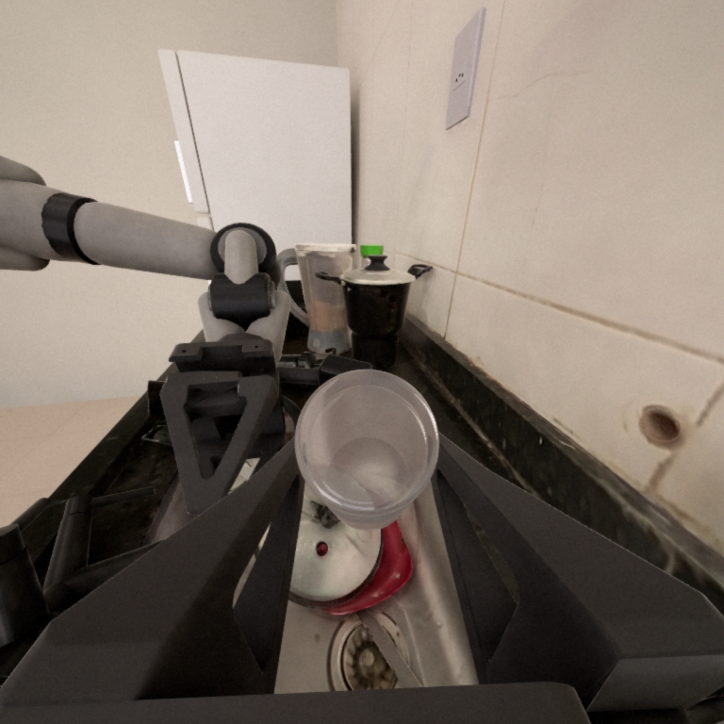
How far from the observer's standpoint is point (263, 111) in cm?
103.9

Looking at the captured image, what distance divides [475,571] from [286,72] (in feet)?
4.84

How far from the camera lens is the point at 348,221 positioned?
1.26 metres

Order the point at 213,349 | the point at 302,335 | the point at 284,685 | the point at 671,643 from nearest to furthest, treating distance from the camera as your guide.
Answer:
the point at 671,643 < the point at 213,349 < the point at 284,685 < the point at 302,335

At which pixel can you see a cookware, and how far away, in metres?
[376,268], 0.533 metres

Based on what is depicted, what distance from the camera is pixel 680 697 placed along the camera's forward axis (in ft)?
0.14

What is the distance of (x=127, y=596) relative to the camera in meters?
0.04

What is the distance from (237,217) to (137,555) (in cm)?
125.4

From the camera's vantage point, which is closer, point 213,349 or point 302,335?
point 213,349

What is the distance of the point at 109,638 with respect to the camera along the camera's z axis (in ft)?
0.12

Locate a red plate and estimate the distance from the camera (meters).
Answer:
[398, 551], 0.405 meters

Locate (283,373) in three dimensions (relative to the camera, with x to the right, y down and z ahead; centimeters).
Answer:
(-6.8, 1.0, 23.9)

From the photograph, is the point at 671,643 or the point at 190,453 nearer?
the point at 671,643

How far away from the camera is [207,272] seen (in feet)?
0.96

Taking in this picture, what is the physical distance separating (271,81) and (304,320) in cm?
100.2

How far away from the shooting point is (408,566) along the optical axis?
381mm

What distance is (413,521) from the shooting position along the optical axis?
435 mm

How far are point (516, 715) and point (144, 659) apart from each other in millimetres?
44

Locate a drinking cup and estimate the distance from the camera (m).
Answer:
(359, 447), 0.088 m

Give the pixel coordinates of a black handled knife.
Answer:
[391, 651]

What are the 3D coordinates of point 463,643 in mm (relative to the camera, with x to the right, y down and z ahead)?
(111, 309, 305)
